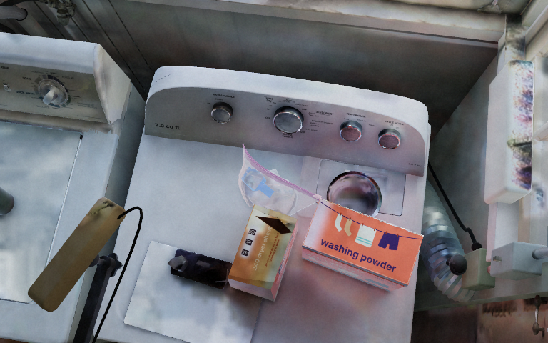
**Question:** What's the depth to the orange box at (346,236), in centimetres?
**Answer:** 104 cm

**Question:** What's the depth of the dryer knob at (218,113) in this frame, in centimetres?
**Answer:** 123 cm

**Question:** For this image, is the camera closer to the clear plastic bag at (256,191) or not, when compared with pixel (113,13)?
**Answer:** yes

